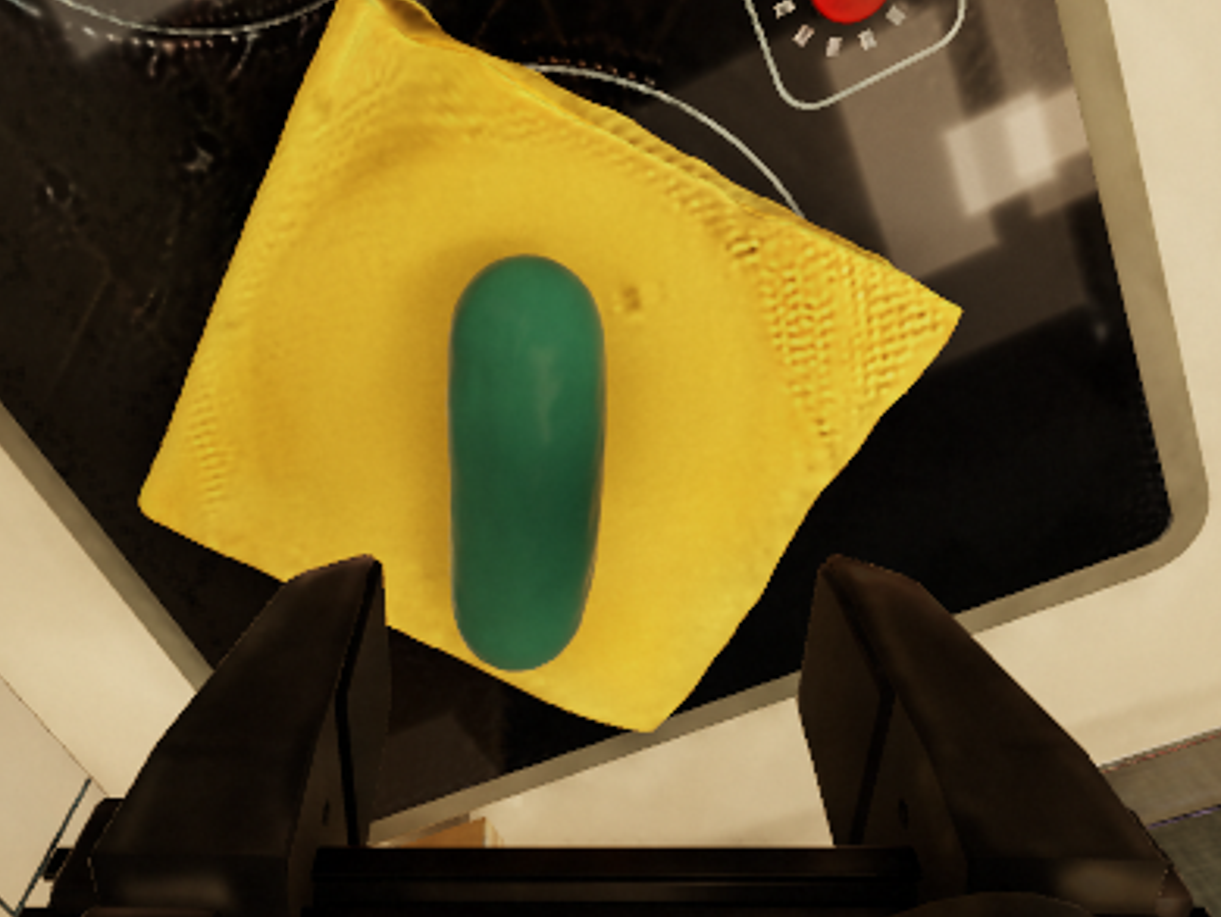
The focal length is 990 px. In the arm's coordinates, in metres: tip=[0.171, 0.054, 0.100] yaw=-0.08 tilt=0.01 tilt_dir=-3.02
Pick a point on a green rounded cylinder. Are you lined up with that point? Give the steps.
Green rounded cylinder: pixel (530, 442)
Spot straight below the gripper: (586, 524)
Gap right in the picture ~ -0.008 m
Gap up in the picture ~ 0.015 m
Picture right, in the arm's axes = (cos(yaw), sin(yaw)) = (cos(-0.08), sin(-0.08)) = (0.997, -0.080)
Picture up, in the arm's axes = (-sin(yaw), cos(yaw)) = (0.080, 0.997)
Move = gap right * picture right + gap up * picture up = -0.008 * (0.997, -0.080) + 0.015 * (0.080, 0.997) = (-0.007, 0.016) m
Goal = tip + move = (0.171, 0.054) + (-0.007, 0.016) = (0.164, 0.070) m
Length of the move = sqrt((-0.007)**2 + 0.016**2) = 0.017 m
Lined up (within 0.02 m)? 0.017 < 0.02, so yes
